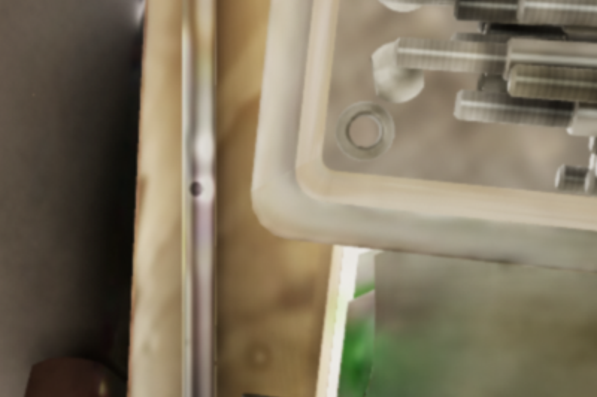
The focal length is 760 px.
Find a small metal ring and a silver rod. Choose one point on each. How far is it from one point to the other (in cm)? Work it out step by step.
Small metal ring: pixel (357, 152), depth ≈ 17.0 cm
Silver rod: pixel (193, 166), depth ≈ 17.7 cm
Gap in the image plane ≈ 3.7 cm
Depth gap = 17.7 - 17.0 = 0.7 cm
Distance = √(gap in the image plane² + depth gap²) = √(3.7² + 0.7²) = 3.8 cm
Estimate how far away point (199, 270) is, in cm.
17.9
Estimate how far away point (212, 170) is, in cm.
17.9
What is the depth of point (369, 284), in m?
0.17
